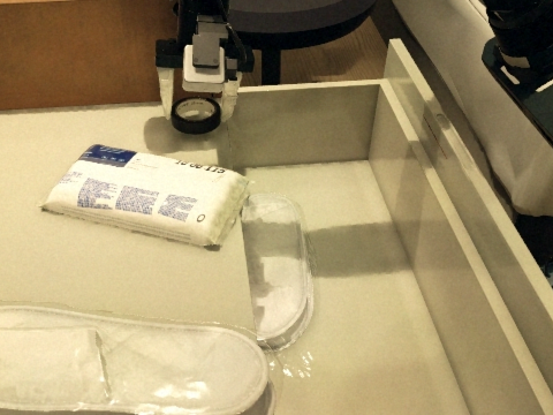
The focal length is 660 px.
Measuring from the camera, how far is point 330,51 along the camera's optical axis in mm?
2258

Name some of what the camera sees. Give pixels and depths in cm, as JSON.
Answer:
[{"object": "black tape roll", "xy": [206, 104], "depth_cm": 82.4}]

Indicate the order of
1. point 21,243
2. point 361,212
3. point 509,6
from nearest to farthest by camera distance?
1. point 21,243
2. point 509,6
3. point 361,212

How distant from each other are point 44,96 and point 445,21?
1.196 metres

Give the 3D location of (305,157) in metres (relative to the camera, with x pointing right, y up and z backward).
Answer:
(0.049, 0.083, -1.096)

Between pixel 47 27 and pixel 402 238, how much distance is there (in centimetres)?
55.6

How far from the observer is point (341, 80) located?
211.3cm

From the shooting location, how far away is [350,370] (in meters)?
0.797

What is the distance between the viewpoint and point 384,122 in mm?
1014

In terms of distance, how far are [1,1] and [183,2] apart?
229 mm

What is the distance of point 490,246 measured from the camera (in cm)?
71.6

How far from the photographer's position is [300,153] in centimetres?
109.0

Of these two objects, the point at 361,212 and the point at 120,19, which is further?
the point at 361,212

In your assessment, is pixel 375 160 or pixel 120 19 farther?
pixel 375 160

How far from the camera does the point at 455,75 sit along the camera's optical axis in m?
1.676

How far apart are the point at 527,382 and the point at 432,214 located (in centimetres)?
26.4

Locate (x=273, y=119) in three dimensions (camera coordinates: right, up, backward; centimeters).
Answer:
(-0.5, 13.9, -103.8)

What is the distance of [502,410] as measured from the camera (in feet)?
2.217
